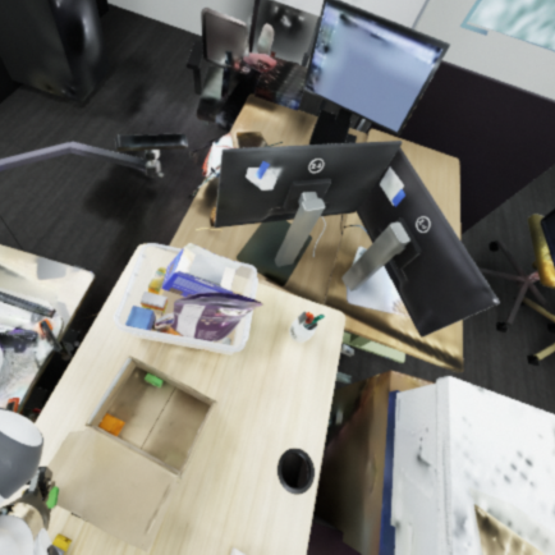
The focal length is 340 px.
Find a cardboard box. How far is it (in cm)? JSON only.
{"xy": [110, 499], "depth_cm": 66.4}
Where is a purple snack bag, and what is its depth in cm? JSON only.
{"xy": [228, 307], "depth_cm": 76.0}
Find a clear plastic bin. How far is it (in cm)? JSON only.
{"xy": [148, 253], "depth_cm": 91.9}
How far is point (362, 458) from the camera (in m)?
1.176
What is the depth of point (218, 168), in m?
1.411
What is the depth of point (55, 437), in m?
0.775
